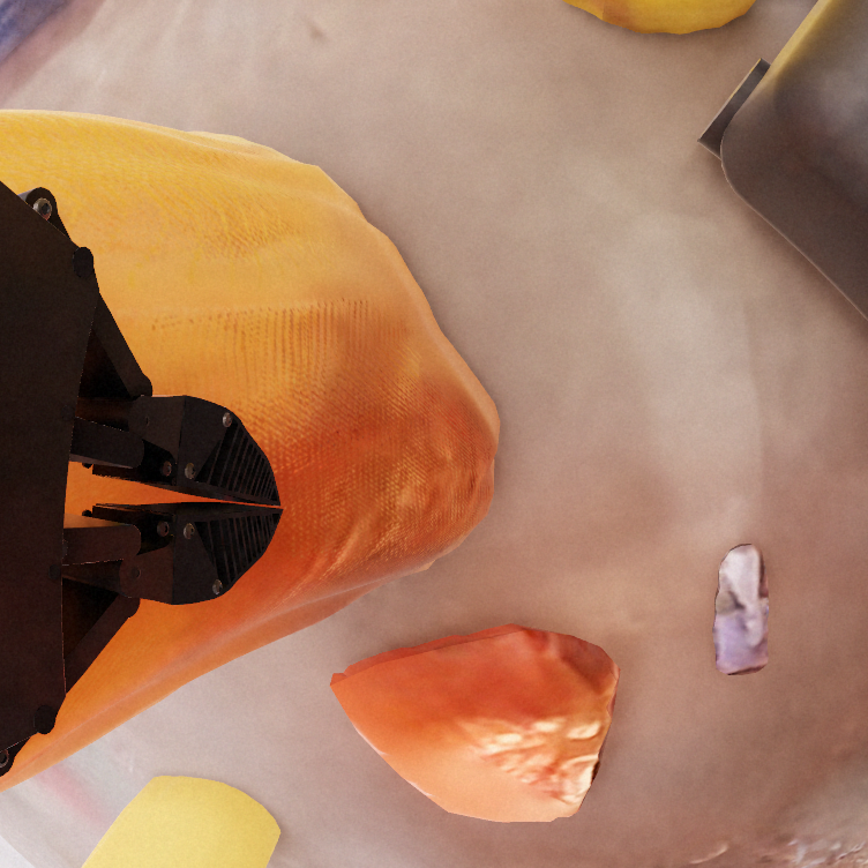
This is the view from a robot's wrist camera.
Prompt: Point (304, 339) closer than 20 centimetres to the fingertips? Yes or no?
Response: Yes.

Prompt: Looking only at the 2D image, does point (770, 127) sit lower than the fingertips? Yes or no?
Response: No.

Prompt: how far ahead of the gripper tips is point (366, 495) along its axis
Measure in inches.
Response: Approximately 4.2 inches.

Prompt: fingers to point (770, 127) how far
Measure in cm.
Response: Approximately 34.7 centimetres.

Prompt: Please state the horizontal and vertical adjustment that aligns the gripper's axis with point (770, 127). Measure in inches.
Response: Right by 9.9 inches, then up by 8.8 inches.

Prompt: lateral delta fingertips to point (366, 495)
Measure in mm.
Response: Right by 12 millimetres.

